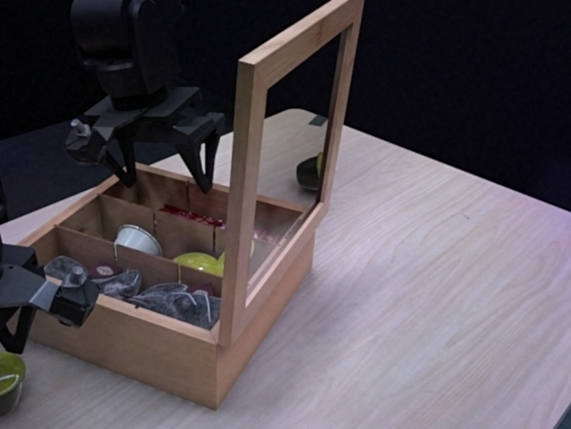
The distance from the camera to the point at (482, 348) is 64.2 cm.
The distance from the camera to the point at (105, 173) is 217.9 cm.
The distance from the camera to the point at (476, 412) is 57.3 cm.
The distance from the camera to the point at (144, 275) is 62.8 cm.
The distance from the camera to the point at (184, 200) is 74.9 cm.
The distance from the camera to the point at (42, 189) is 156.7 cm.
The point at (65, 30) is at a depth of 235.5 cm.
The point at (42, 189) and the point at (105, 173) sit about 61.7 cm from each other.
